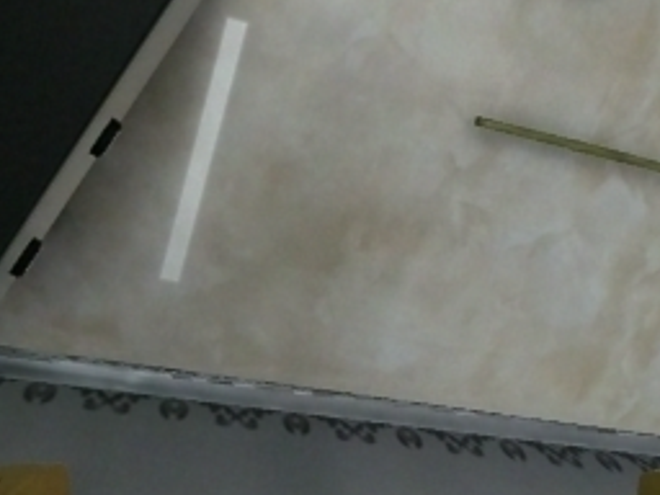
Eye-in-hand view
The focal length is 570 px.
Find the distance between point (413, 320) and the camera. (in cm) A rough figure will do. ~24 cm
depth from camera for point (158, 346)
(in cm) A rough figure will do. ~23 cm
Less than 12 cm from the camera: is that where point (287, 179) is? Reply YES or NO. NO
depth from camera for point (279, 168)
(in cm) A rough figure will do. ~21 cm
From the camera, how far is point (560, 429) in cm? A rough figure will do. ~29 cm
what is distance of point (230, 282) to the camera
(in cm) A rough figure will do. ~22 cm
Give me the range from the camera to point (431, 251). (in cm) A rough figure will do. ~23 cm
